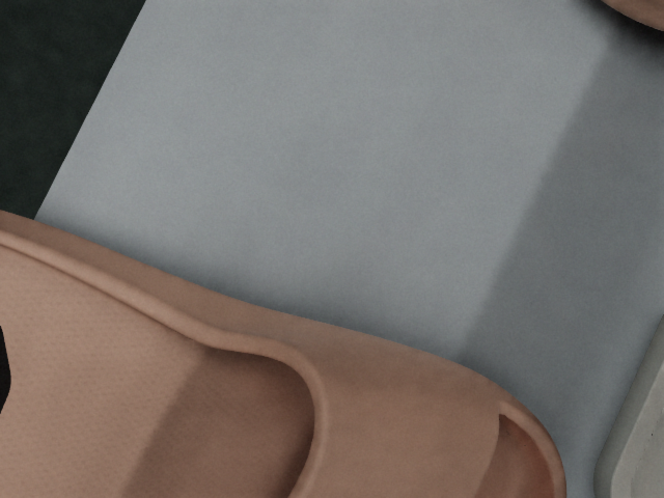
Point 569,208 sits deeper in the scene than point 523,416, by 0.045 meters.
The image puts point 163,208 at a depth of 0.245 meters.
Going straight from point 175,229 to point 569,208 covers 0.161 meters.
In the depth comparison of point 175,229 and point 514,180, the closer one is point 175,229.
The distance from the camera to point 463,330 comes out to 0.280 meters.
The camera sees point 366,85 at a depth of 0.266 meters.
